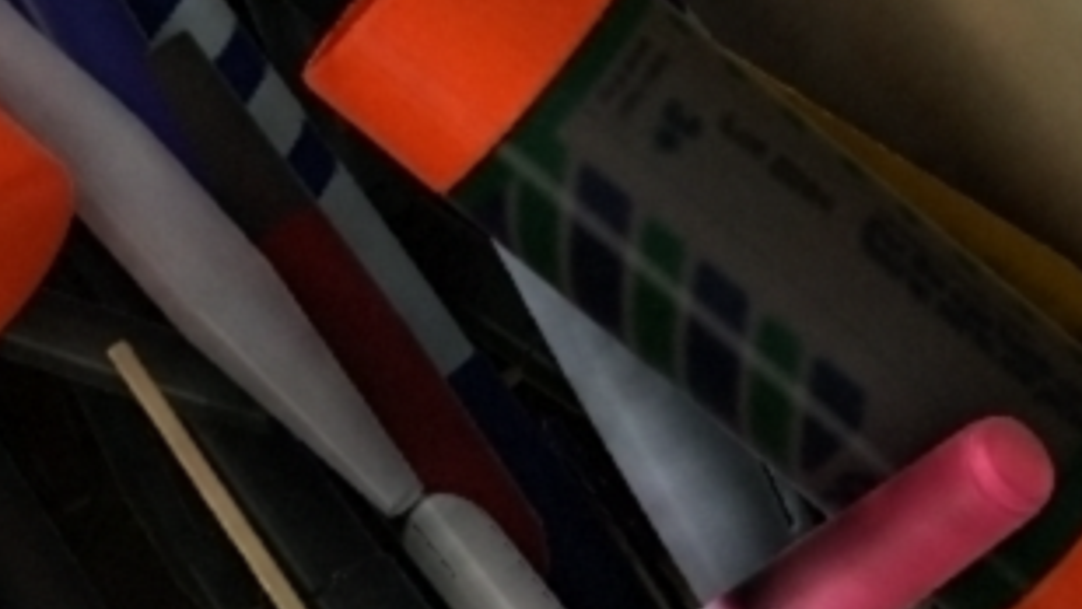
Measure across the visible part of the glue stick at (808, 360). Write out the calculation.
Actual span ~ 2.6 cm
Edge pixels: (740, 443), (927, 217)
Span in the image = sqrt((927 - 740)**2 + (443 - 217)**2) = 293 px
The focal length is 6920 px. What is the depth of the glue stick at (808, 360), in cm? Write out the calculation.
Distance from the camera = focal length * actual span / span in the image = 6920 * 2.6 / 293 = 61.4 cm
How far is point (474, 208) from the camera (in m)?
0.61
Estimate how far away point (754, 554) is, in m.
0.62
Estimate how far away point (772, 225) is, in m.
0.60
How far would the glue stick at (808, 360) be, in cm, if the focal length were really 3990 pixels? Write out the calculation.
Distance from the camera = focal length * actual span / span in the image = 3990 * 2.6 / 293 = 35.4 cm
